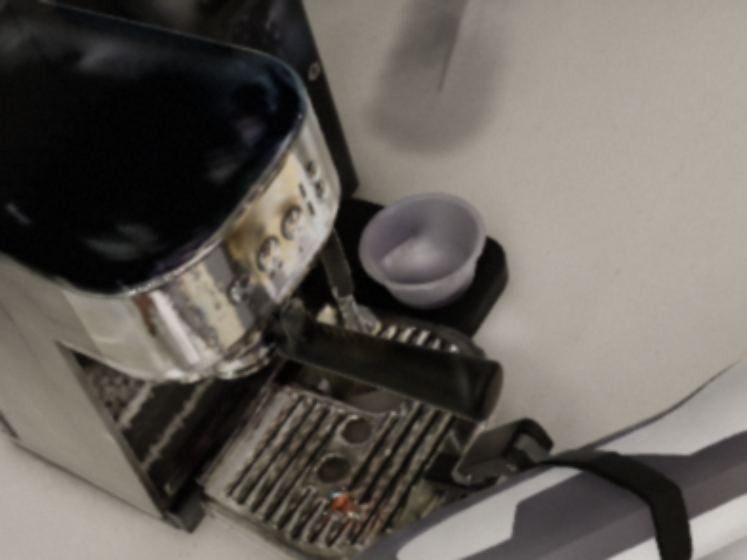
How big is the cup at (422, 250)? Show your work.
Actual span: about 8.4 cm
Endpoints: (386, 287), (470, 203)
Span in pixels = sqrt((470 - 386)^2 + (287 - 203)^2) = 119 px
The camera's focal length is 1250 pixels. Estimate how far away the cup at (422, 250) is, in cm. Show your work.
Distance = focal length * actual span / span in pixels = 1250 * 8.4 / 119 = 88.2 cm
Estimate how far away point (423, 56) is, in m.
1.038
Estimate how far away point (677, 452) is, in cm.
42.2
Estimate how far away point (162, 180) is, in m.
0.602
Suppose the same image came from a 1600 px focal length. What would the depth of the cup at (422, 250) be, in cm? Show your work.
Distance = focal length * actual span / span in pixels = 1600 * 8.4 / 119 = 112.9 cm
